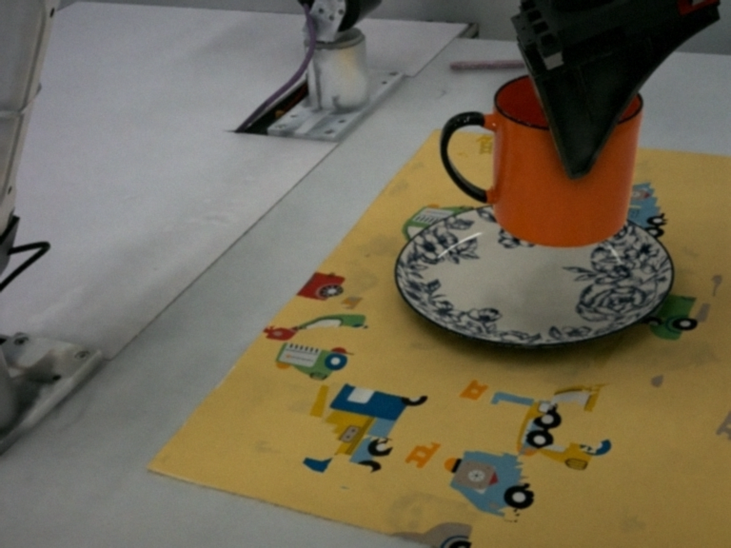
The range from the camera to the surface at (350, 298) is 32.6 inches.
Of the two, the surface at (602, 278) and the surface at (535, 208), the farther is the surface at (602, 278).
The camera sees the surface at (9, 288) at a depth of 34.8 inches.
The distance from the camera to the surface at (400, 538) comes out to 23.6 inches.
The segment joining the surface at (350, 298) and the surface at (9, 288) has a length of 11.9 inches.
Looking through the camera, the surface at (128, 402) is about 28.9 inches away.
